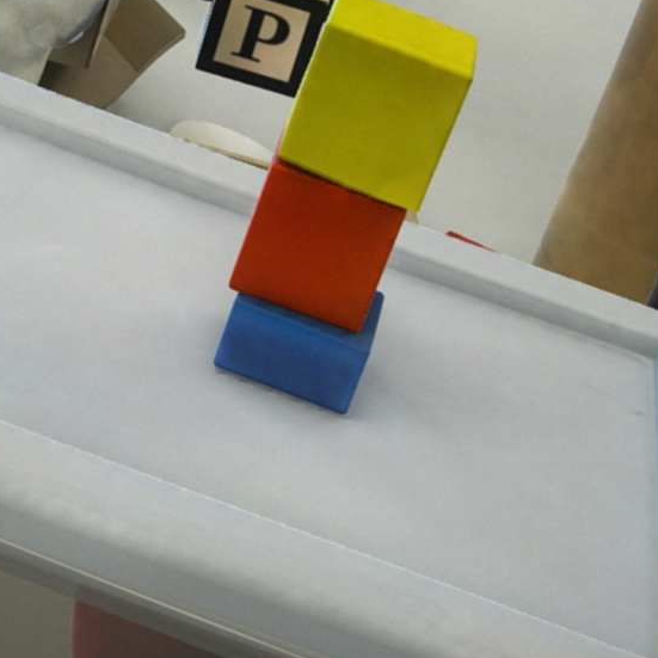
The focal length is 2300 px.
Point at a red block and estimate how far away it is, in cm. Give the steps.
Location: (337, 257)
Edge pixels: (255, 204), (390, 253)
Size in pixels = √((390 − 255)² + (253 − 204)²) = 144 px
Physical size ≈ 2.9 cm
Depth = focal length × physical size ÷ size in pixels = 2300 × 2.9 ÷ 144 = 46.3 cm
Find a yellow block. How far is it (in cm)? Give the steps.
Location: (380, 127)
Edge pixels: (307, 70), (452, 128)
Size in pixels = √((452 − 307)² + (128 − 70)²) = 156 px
Physical size ≈ 3.1 cm
Depth = focal length × physical size ÷ size in pixels = 2300 × 3.1 ÷ 156 = 45.7 cm
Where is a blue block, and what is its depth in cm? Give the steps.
Location: (275, 358)
Edge pixels: (233, 305), (368, 356)
Size in pixels = √((368 − 233)² + (356 − 305)²) = 144 px
Physical size ≈ 3.0 cm
Depth = focal length × physical size ÷ size in pixels = 2300 × 3.0 ÷ 144 = 47.9 cm
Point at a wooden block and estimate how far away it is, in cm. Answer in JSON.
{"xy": [286, 22], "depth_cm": 61.1}
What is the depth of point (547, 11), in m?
1.286
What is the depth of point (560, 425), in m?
0.508
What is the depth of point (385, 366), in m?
0.510
